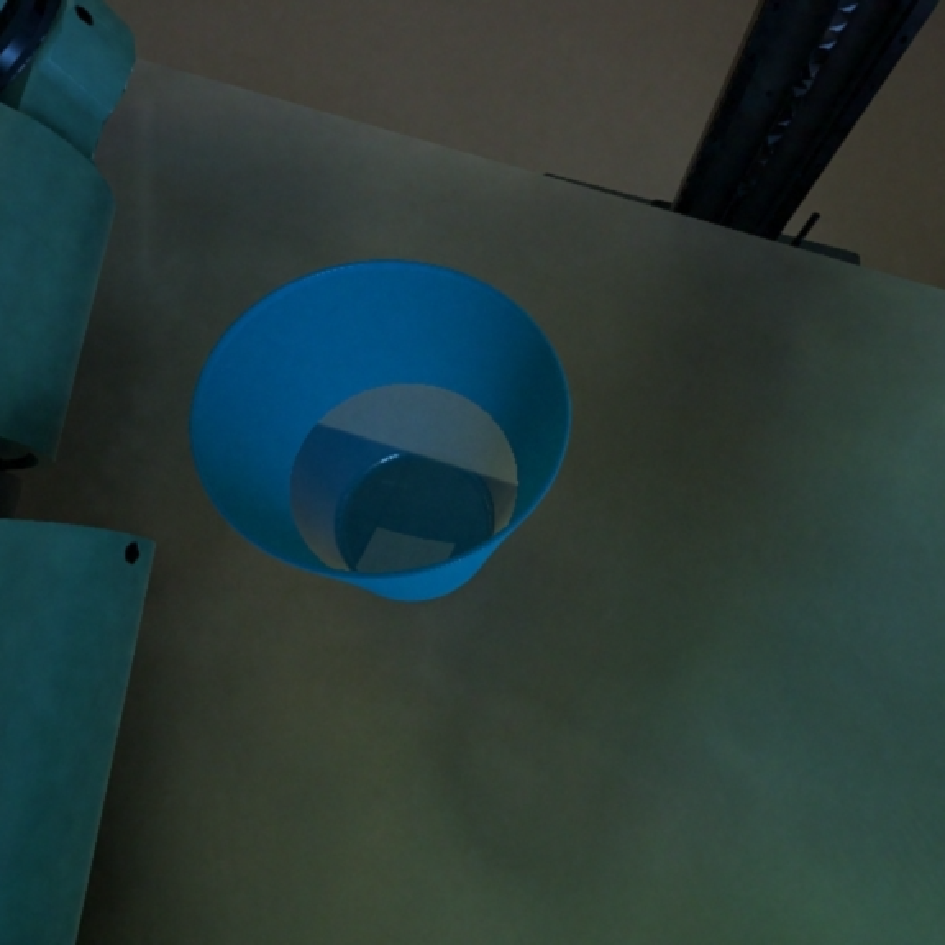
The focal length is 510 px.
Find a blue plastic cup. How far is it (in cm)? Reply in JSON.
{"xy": [368, 445], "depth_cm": 14.8}
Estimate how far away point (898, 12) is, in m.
0.47
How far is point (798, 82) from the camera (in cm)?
51.4
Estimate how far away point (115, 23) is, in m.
0.14
